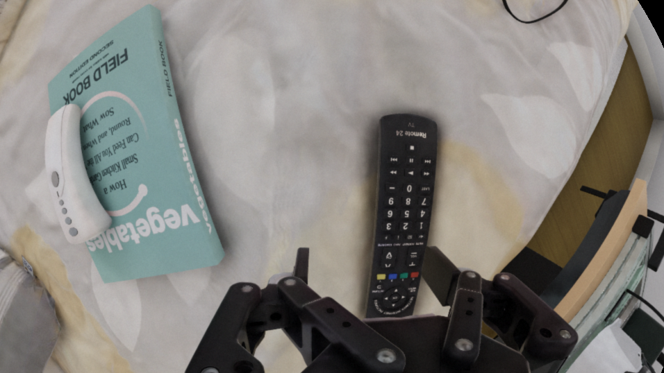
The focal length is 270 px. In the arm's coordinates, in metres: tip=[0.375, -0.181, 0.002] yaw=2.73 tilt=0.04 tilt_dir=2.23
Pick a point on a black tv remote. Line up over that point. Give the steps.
Black tv remote: pixel (392, 299)
Going straight down, the gripper lands at: (352, 223)
Error right in the image ≈ 0.040 m
Error up in the image ≈ -0.069 m
Image right, in the arm's axes = (cos(yaw), sin(yaw)) = (cos(2.73), sin(2.73)) = (-0.916, 0.400)
Image up, in the arm's axes = (-sin(yaw), cos(yaw)) = (-0.400, -0.916)
Move = error right · image right + error up · image up = 0.040 · (-0.916, 0.400) + (-0.069) · (-0.400, -0.916) = (-0.009, 0.079) m
Target = tip + move = (0.375, -0.181) + (-0.009, 0.079) = (0.366, -0.102) m
Distance to move = √((-0.009)² + 0.079²) = 0.080 m
Lined up to begin with (within 0.02 m)? 0.080 ≥ 0.02, so no
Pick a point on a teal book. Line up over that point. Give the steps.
Teal book: pixel (135, 169)
Going straight down, the gripper lands at: (352, 223)
Error right in the image ≈ -0.185 m
Error up in the image ≈ 0.054 m
Image right, in the arm's axes = (cos(yaw), sin(yaw)) = (cos(2.73), sin(2.73)) = (-0.916, 0.400)
Image up, in the arm's axes = (-sin(yaw), cos(yaw)) = (-0.400, -0.916)
Move = error right · image right + error up · image up = -0.185 · (-0.916, 0.400) + 0.054 · (-0.400, -0.916) = (0.148, -0.123) m
Target = tip + move = (0.375, -0.181) + (0.148, -0.123) = (0.523, -0.304) m
Distance to move = √(0.148² + (-0.123)²) = 0.192 m
Lined up to begin with (within 0.02 m)? 0.192 ≥ 0.02, so no
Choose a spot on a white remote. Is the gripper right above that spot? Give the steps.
White remote: pixel (76, 224)
Going straight down, the gripper lands at: (352, 223)
Error right in the image ≈ -0.246 m
Error up in the image ≈ 0.013 m
Image right, in the arm's axes = (cos(yaw), sin(yaw)) = (cos(2.73), sin(2.73)) = (-0.916, 0.400)
Image up, in the arm's axes = (-sin(yaw), cos(yaw)) = (-0.400, -0.916)
Move = error right · image right + error up · image up = -0.246 · (-0.916, 0.400) + 0.013 · (-0.400, -0.916) = (0.220, -0.110) m
Target = tip + move = (0.375, -0.181) + (0.220, -0.110) = (0.595, -0.291) m
Distance to move = √(0.220² + (-0.110)²) = 0.246 m
Lined up (within 0.02 m)? 0.246 ≥ 0.02, so no
